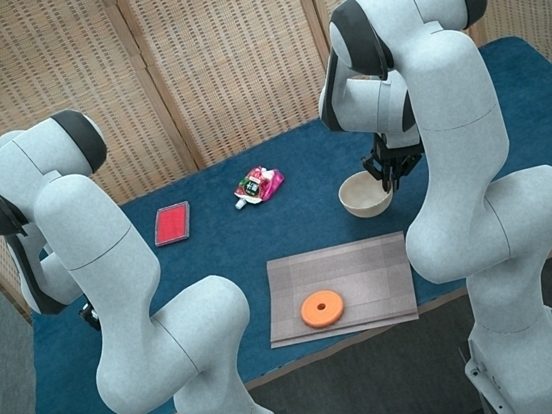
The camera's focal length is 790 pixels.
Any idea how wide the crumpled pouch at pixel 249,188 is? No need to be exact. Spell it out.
eleven centimetres

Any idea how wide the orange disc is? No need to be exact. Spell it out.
nine centimetres

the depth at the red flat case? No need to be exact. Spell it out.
one hundred ninety-one centimetres

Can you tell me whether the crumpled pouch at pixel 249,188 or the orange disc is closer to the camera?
the orange disc

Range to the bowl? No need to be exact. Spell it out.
one hundred seventy-five centimetres

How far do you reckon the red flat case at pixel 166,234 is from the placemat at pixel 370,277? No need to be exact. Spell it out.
fifty-four centimetres

